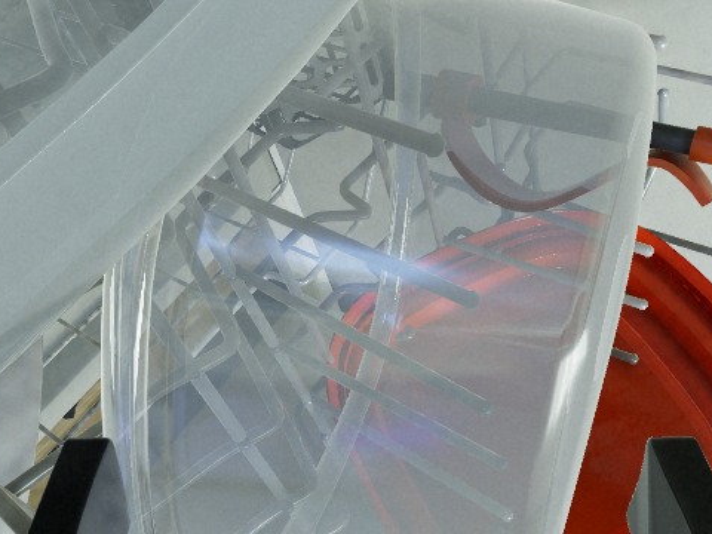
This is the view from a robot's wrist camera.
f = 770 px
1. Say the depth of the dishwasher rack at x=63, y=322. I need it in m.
About 0.518 m.
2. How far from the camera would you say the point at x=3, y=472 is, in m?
About 0.223 m.
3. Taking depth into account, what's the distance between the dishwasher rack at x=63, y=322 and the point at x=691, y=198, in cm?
About 45.0 cm.
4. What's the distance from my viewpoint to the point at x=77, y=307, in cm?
About 63.8 cm.
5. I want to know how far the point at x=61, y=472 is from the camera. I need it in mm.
About 116 mm.
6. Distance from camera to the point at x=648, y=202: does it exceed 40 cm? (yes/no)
Yes.
